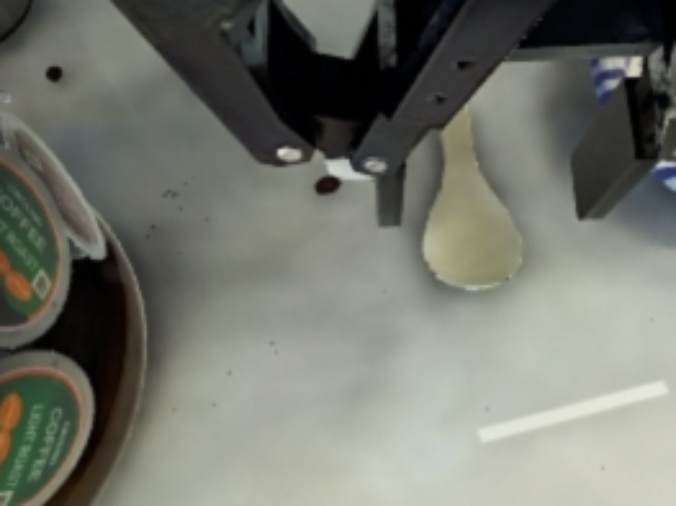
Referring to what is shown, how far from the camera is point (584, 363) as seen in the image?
0.189 metres

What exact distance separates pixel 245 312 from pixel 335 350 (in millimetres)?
39

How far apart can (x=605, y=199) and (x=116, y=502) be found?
18.1cm

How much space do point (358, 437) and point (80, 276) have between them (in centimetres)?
11.7

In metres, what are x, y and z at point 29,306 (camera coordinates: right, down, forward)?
(-0.076, 0.015, 0.136)

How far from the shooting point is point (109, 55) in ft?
0.954

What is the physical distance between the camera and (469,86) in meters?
0.092

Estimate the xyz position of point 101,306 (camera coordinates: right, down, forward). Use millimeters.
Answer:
(-85, 21, 196)

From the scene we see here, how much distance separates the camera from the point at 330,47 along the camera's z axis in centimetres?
28.0

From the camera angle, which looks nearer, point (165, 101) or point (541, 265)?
point (541, 265)

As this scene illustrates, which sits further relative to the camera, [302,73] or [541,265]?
[541,265]

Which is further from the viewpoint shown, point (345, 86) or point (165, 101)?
point (165, 101)

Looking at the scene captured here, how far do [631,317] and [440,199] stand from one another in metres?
0.084

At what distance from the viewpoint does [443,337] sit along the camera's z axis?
0.199 metres

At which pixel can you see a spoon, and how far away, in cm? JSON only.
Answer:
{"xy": [456, 247], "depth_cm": 21.5}

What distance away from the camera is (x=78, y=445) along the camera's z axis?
15.8 cm

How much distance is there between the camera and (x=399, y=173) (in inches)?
5.20

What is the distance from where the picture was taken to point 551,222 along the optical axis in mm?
220
